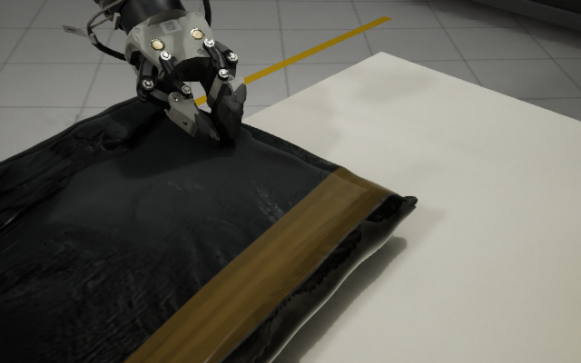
- How far away does the surface at 341,179 sit from the point where this was shot? Reply in plain English.
- That's 588mm.
- How far is the surface at 99,184 from where the picture was taken? Reply in plain English.
- Roughly 570mm.
- Tell me if the surface at 302,211 is nearer to the camera than 230mm.
- No
